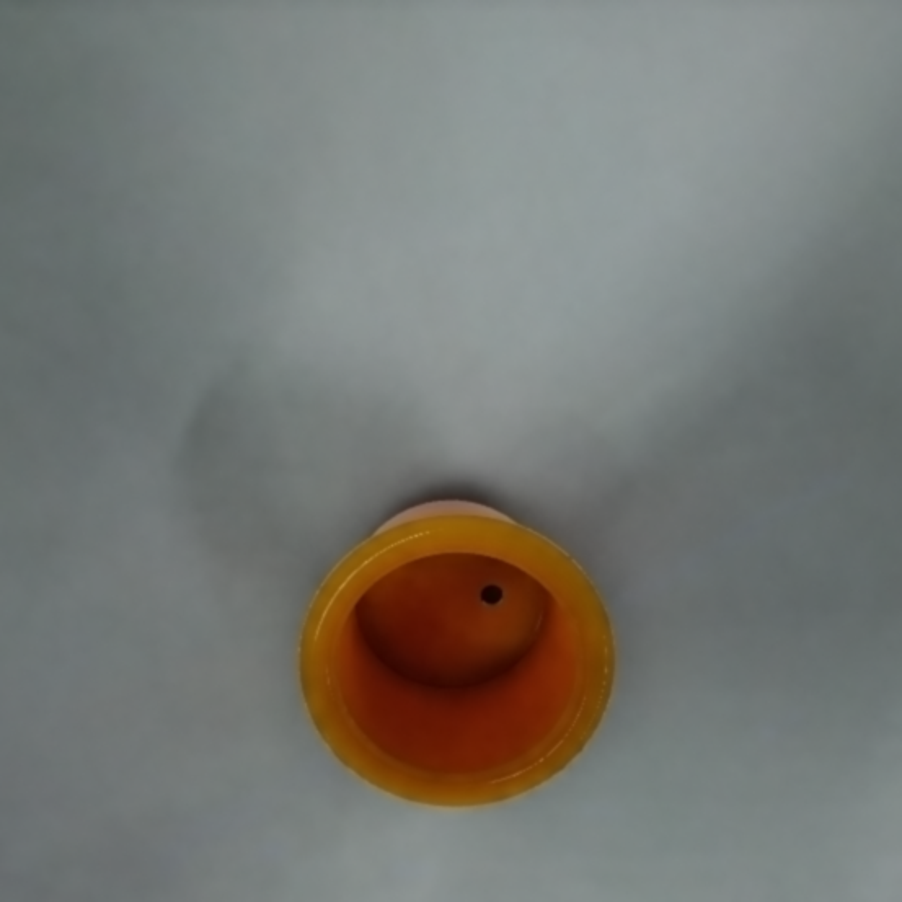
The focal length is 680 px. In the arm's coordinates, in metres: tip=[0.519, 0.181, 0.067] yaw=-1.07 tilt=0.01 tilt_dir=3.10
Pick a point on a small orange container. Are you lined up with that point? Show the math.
Small orange container: pixel (441, 680)
Where the gripper would land: (423, 624)
Error right in the picture ~ 0.004 m
Error up in the picture ~ -0.013 m
Picture right, in the arm's axes = (cos(yaw), sin(yaw)) = (cos(-1.07), sin(-1.07)) = (0.480, -0.877)
Picture up, in the arm's axes = (-sin(yaw), cos(yaw)) = (0.877, 0.480)
Move = error right * picture right + error up * picture up = 0.004 * (0.480, -0.877) + (-0.013) * (0.877, 0.480) = (-0.009, -0.010) m
New position = tip + move = (0.519, 0.181) + (-0.009, -0.010) = (0.510, 0.171) m
Distance to move = sqrt((-0.009)**2 + (-0.010)**2) = 0.013 m
Lined up (within 0.02 m)? 0.013 < 0.02, so yes
